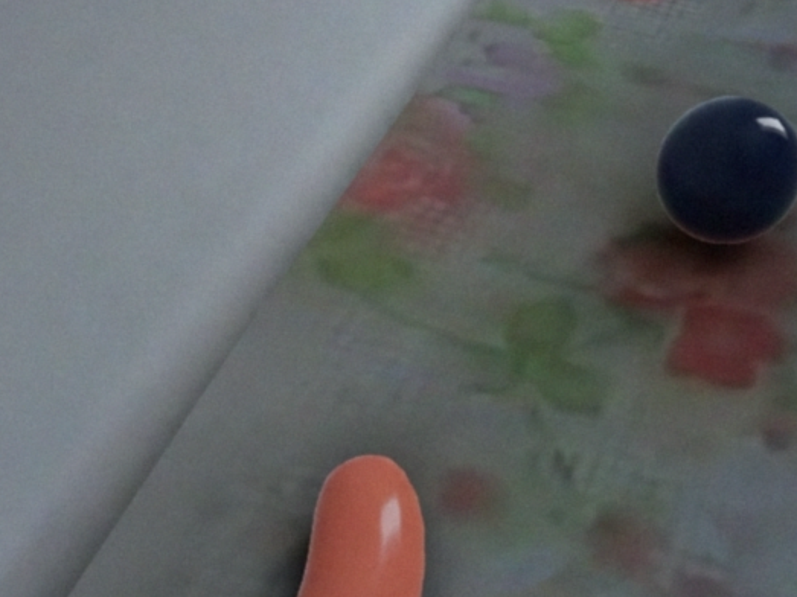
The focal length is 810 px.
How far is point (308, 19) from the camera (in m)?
0.213
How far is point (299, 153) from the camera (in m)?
0.220
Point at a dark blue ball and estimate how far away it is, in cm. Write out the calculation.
Location: (738, 146)
Opposite edges: (729, 96), (729, 243)
Span in pixels = 243 - 96 = 147 px
Real span ≈ 3.2 cm
Depth = focal length × real span / span in pixels = 810 × 3.2 / 147 = 17.6 cm
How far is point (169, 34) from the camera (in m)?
0.168
